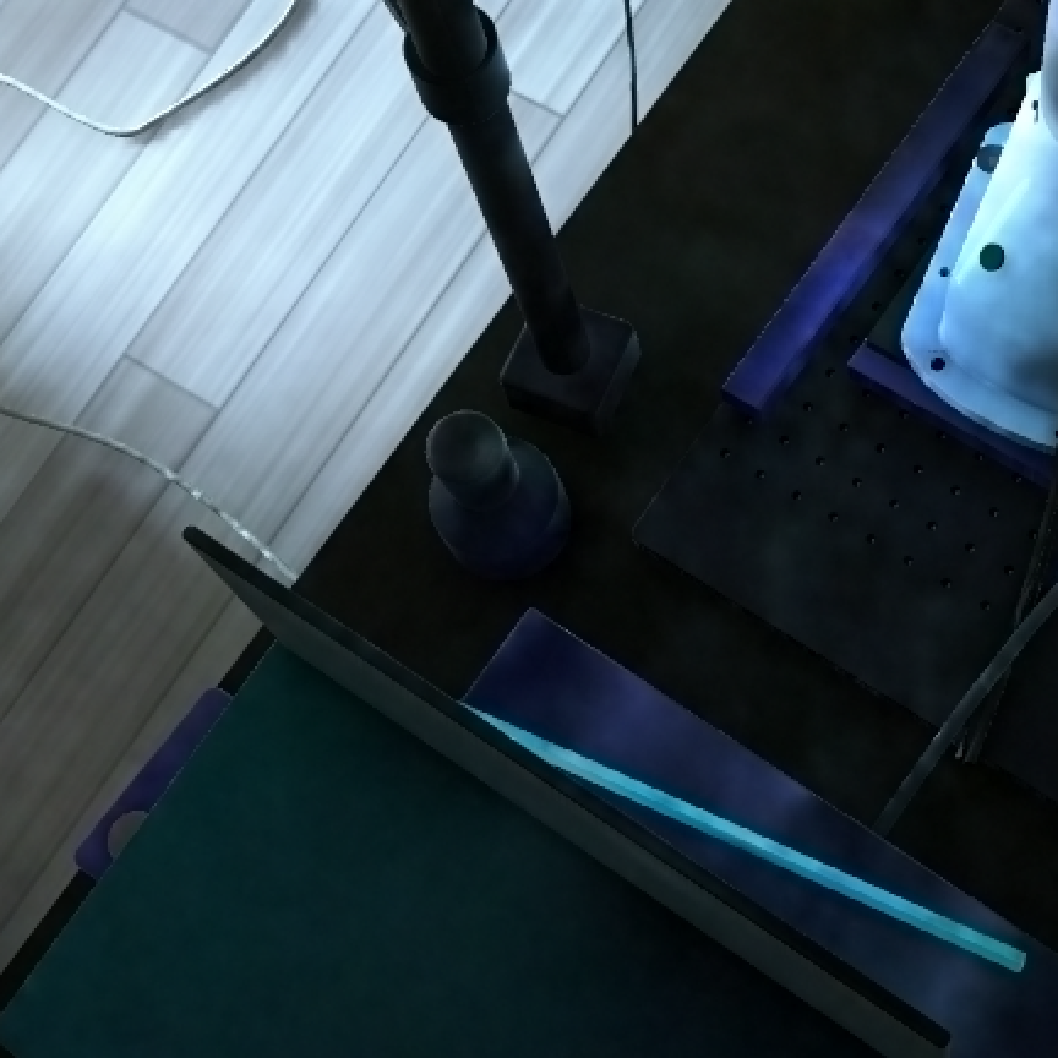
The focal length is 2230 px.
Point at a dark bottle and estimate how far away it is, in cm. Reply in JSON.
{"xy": [488, 478], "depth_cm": 121.9}
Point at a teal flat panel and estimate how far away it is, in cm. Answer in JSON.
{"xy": [265, 855], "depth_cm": 115.9}
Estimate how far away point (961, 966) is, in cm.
112.1
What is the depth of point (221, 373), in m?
2.224
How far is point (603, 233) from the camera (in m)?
1.392
